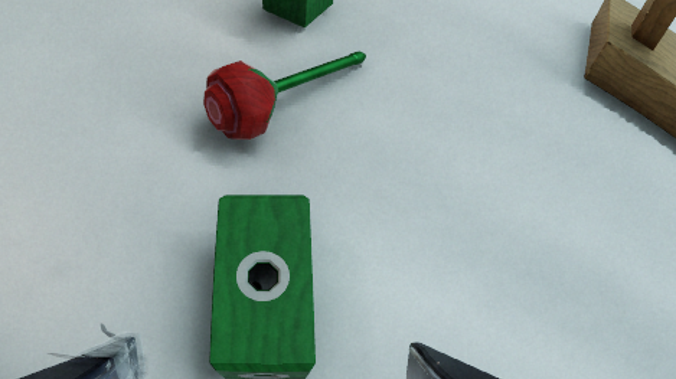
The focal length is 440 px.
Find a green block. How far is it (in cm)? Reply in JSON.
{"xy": [248, 345], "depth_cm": 11.0}
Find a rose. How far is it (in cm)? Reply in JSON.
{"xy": [241, 107], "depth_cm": 15.9}
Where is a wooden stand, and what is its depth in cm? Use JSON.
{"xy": [619, 42], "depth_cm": 18.6}
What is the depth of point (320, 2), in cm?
21.8
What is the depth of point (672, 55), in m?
0.186
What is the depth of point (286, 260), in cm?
12.3
